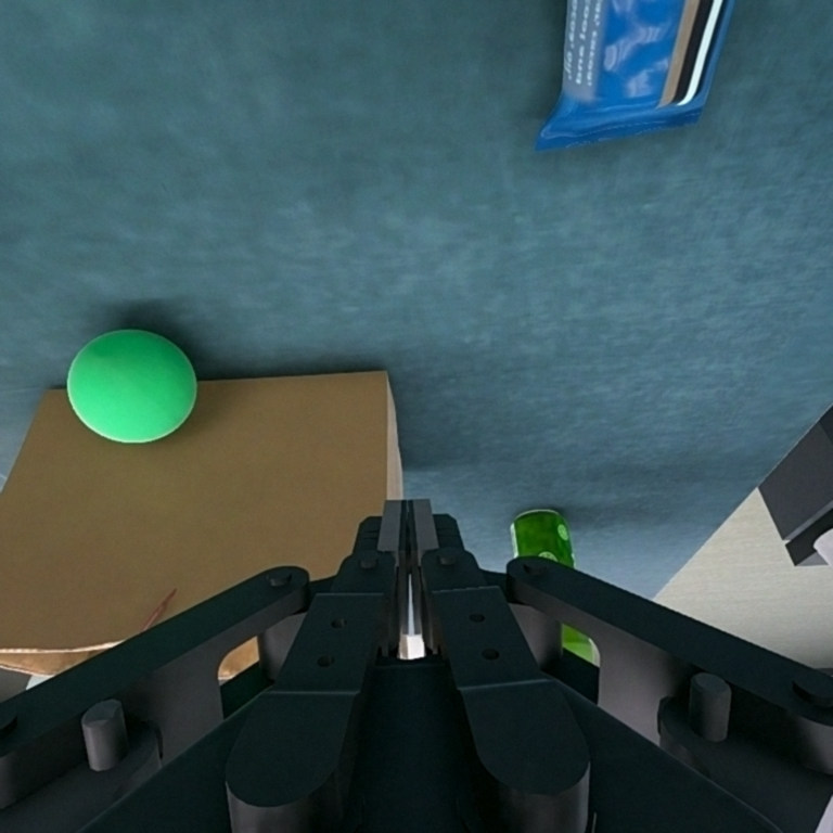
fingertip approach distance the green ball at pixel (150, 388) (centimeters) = 12.4
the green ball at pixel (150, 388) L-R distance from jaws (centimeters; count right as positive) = -13.3
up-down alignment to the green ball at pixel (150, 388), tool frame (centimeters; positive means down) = -2.7
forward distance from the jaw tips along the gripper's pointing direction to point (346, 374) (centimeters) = 18.6
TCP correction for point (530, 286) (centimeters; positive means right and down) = [6.7, -8.0]
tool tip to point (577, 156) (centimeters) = 17.8
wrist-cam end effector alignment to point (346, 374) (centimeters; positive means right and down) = [-3.9, -2.7]
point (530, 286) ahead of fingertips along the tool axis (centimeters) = 14.2
